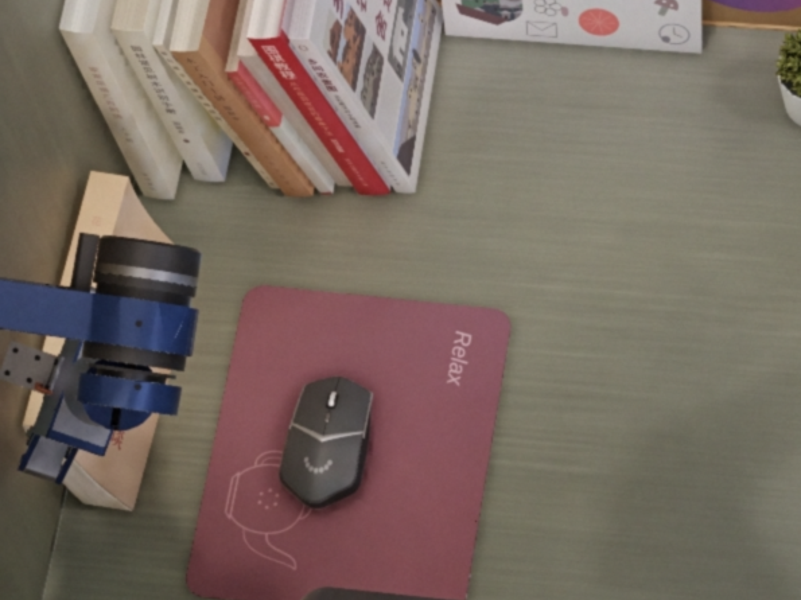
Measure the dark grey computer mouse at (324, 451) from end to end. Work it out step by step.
Actual size ≈ 10.7 cm
Endpoints: (313, 508), (340, 376)
Size in the image = √((340 − 313)² + (508 − 376)²) = 135 px
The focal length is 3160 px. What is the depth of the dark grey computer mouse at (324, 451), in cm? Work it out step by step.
Distance = focal length × actual size / size in the image = 3160 × 10.7 / 135 = 250.5 cm
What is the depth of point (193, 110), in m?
2.41
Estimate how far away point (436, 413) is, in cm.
240.7
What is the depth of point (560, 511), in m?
2.37
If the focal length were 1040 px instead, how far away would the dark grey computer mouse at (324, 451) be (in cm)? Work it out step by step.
Distance = focal length × actual size / size in the image = 1040 × 10.7 / 135 = 82.4 cm
